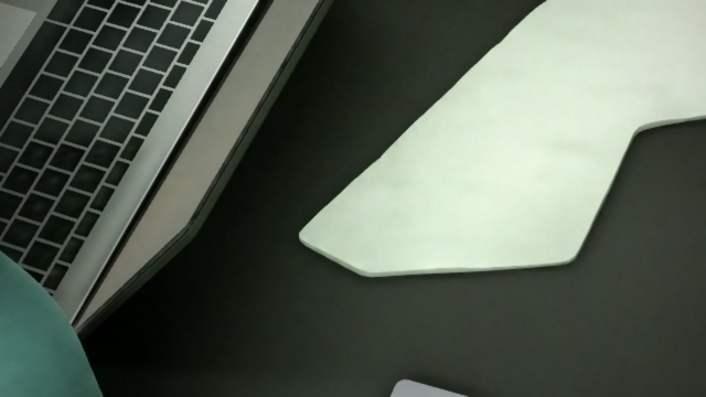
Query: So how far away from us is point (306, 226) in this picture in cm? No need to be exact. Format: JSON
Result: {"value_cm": 99}
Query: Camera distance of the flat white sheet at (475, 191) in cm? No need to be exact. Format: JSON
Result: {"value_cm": 99}
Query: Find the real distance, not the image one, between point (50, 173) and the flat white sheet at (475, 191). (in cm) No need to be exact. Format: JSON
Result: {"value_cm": 24}
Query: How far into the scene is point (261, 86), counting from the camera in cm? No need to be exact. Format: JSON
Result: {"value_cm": 86}
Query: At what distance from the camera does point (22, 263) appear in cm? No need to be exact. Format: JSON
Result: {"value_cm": 99}
